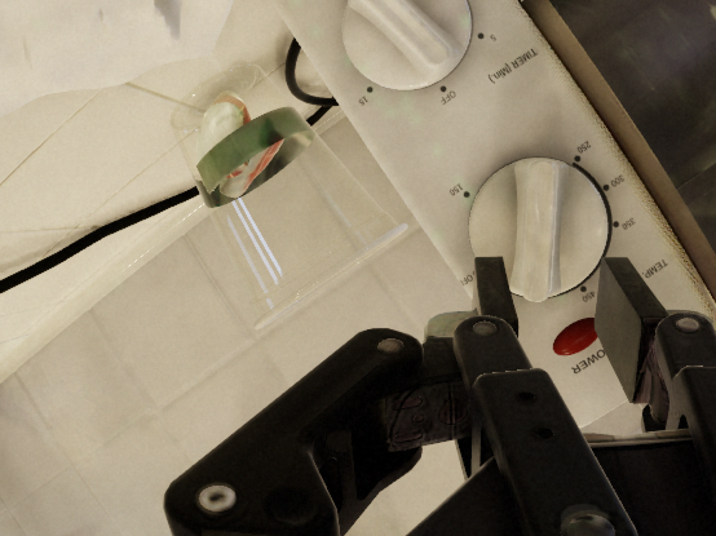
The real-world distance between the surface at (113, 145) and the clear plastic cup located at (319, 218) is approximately 0.11 m.
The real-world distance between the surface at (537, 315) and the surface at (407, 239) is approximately 0.29 m.
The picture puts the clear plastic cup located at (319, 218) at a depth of 0.29 m.
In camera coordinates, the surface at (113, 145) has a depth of 0.30 m.
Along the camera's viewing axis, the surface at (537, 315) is 0.20 m out.
